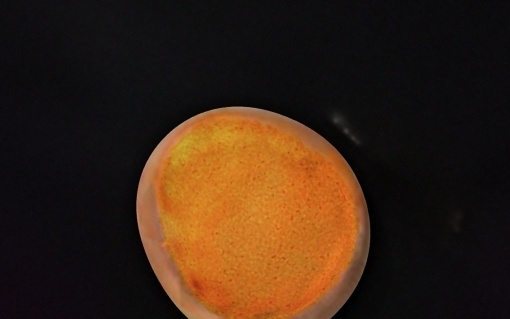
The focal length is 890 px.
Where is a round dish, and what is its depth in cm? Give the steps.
Pixel: (220, 223)
Edges: (137, 212), (368, 212)
Apparent size = 368 - 137 = 231 px
Actual size: about 9.7 cm
Depth = focal length * actual size / apparent size = 890 * 9.7 / 231 = 37.4 cm
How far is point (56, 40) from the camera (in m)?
0.406
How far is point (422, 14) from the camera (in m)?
0.414
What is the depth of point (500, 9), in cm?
41.6
